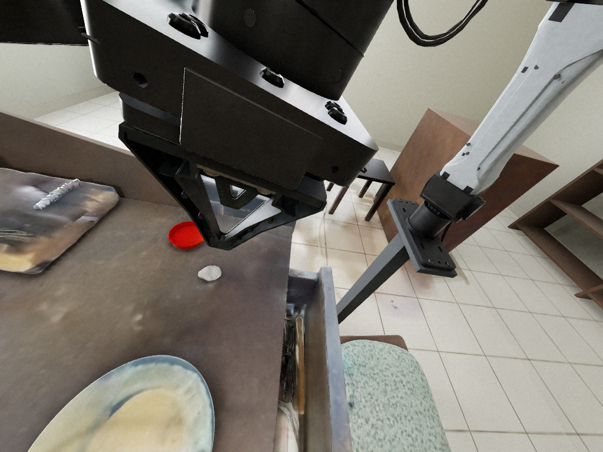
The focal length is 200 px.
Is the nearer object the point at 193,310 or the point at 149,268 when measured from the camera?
the point at 193,310

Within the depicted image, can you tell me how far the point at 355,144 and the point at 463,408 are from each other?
1449mm

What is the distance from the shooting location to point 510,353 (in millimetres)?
1163

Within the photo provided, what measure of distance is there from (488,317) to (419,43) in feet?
6.09

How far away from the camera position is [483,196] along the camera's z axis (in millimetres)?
1157

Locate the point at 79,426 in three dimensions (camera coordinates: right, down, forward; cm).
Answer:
(-17.4, 15.7, 15.3)

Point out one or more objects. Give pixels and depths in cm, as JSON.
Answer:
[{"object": "dark stool", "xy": [376, 168], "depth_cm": 152.8}, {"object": "long brown bar", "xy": [299, 324], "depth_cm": 39.0}]

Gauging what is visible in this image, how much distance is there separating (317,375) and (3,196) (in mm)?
476

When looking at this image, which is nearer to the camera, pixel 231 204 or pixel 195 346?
pixel 231 204

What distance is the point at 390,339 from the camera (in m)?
0.62

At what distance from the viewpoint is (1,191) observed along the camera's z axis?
0.833ft

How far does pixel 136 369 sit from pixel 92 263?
6.39 inches

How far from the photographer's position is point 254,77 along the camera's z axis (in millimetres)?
42

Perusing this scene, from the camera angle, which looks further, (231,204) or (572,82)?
(572,82)

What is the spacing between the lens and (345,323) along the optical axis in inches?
42.42

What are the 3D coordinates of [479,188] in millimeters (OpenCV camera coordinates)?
(264, -55, 289)

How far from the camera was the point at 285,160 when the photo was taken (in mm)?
51

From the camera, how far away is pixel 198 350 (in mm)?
212
